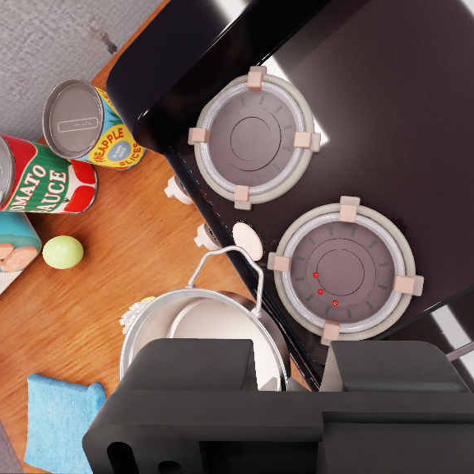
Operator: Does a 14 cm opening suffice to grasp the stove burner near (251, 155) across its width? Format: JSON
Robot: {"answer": true}
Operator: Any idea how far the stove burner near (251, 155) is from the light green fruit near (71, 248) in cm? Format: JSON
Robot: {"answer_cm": 22.5}
